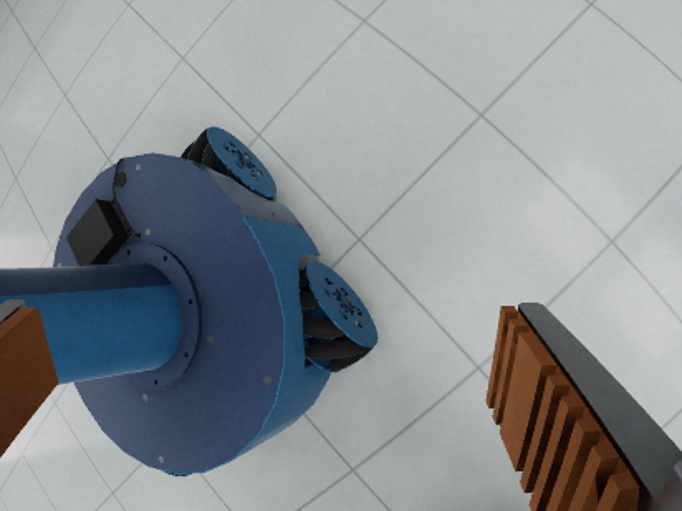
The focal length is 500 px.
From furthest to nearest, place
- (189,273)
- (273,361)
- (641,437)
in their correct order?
1. (189,273)
2. (273,361)
3. (641,437)

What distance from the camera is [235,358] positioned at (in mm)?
742

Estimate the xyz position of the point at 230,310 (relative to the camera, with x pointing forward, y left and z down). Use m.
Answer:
(0.747, 0.167, 0.082)

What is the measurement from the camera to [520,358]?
0.058 m

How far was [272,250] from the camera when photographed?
75.7cm

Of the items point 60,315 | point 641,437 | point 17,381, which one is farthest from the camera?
point 60,315

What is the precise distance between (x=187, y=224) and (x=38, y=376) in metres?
0.746

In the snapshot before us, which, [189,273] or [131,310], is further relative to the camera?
[189,273]

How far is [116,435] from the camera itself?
2.742 feet

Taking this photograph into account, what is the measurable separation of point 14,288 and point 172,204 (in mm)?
329

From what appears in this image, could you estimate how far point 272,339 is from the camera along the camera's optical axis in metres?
0.720

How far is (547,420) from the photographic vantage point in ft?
0.162

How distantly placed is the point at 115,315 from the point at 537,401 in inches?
26.71

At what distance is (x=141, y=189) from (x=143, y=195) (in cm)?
1.3

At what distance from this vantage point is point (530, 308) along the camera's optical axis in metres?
0.067

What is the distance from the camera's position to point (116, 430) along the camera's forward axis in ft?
2.741

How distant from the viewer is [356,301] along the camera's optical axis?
91.6 cm

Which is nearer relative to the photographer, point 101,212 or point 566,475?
point 566,475

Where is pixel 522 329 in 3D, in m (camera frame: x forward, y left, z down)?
(0.061, -0.023, 0.009)

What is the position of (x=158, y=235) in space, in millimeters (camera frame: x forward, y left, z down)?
(803, 306, -35)

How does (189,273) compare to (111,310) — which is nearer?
(111,310)

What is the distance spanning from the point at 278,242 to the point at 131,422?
0.428 meters

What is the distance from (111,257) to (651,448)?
918mm
